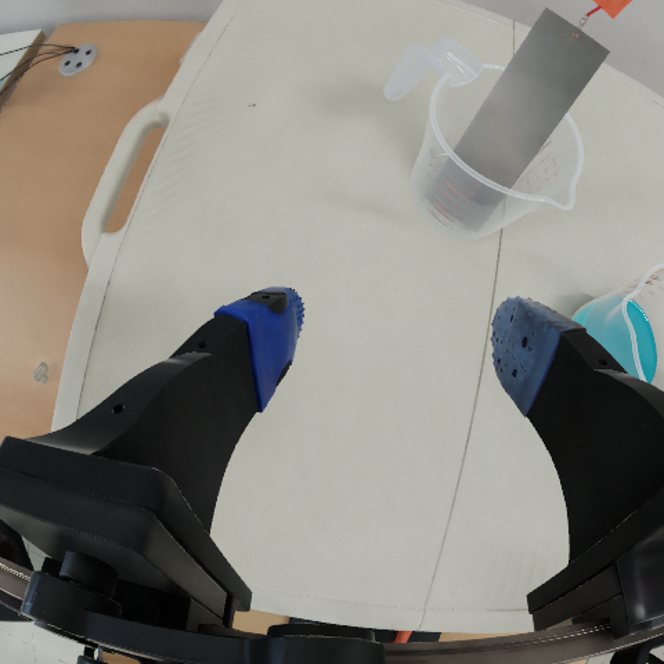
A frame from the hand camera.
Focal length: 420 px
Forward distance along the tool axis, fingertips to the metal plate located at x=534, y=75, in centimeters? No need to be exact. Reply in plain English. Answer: The forward distance from the fingertips along the gripper's axis to the metal plate located at x=534, y=75 is 15 cm.
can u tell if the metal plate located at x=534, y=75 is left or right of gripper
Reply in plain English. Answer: Aligning the TCP with the metal plate located at x=534, y=75 requires a shift to the right.
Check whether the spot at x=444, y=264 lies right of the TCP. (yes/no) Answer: yes
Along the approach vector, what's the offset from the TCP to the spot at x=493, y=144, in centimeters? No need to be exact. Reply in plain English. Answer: Depth-wise, along the approach, the spot at x=493, y=144 lies in front of the fingers by 15 cm.
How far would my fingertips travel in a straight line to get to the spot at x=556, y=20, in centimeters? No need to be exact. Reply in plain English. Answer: The gap from the gripper tips to the spot at x=556, y=20 is around 20 cm.
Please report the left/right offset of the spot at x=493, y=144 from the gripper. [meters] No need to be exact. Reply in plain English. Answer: The lateral shift required before the jaws line up with the spot at x=493, y=144 is 0.07 m to the right.
